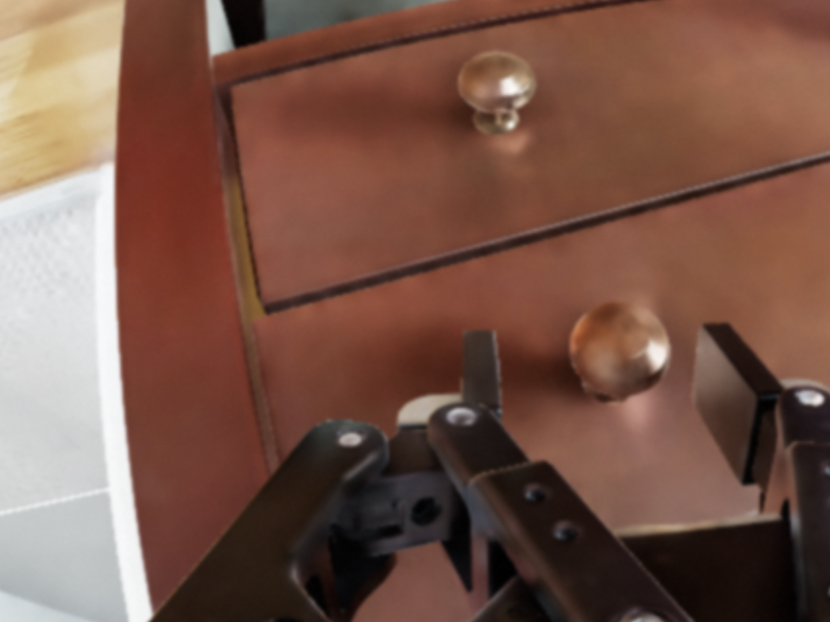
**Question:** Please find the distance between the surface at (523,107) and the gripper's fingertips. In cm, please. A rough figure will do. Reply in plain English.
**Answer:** The surface at (523,107) lies roughly 11 cm from the fingertips.

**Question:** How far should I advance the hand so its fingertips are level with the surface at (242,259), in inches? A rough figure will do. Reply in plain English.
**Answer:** The gripper's remaining advance to be level with the surface at (242,259) is 3 in.

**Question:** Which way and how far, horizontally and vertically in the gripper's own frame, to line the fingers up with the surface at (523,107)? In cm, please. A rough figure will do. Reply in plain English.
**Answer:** Aligning the claw with the surface at (523,107) in gripper coordinates takes 1 cm to the left and 5 cm up.

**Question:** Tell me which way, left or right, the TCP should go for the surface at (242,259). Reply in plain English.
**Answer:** Relative to the gripper, the surface at (242,259) is on the left.

